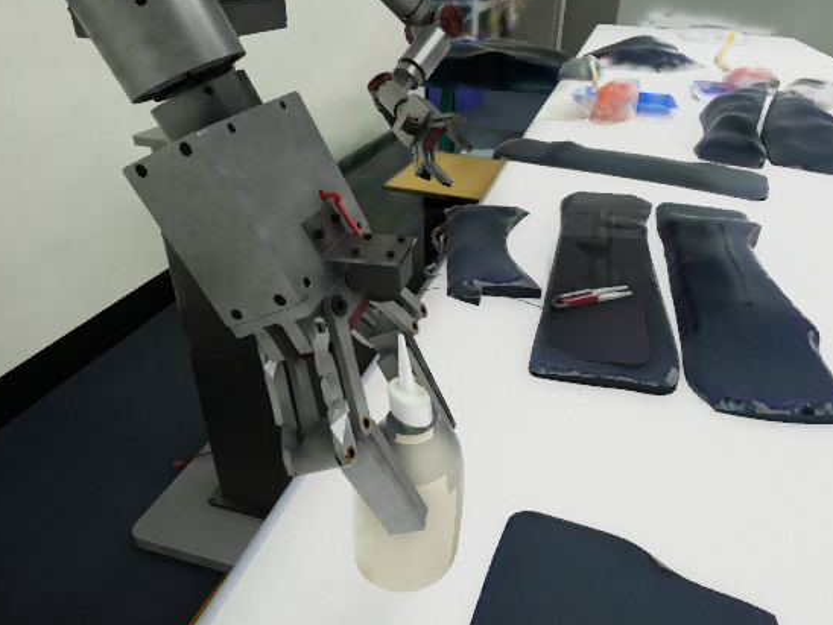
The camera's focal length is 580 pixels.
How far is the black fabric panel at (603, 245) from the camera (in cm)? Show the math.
Physical size: about 11.5 cm
Edges: (559, 245), (641, 245)
Apparent size = 641 - 559 = 82 px
Distance from the camera = focal length * physical size / apparent size = 580 * 11.5 / 82 = 81.3 cm
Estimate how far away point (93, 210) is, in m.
1.70
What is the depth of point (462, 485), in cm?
32.3
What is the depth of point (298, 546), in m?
0.44
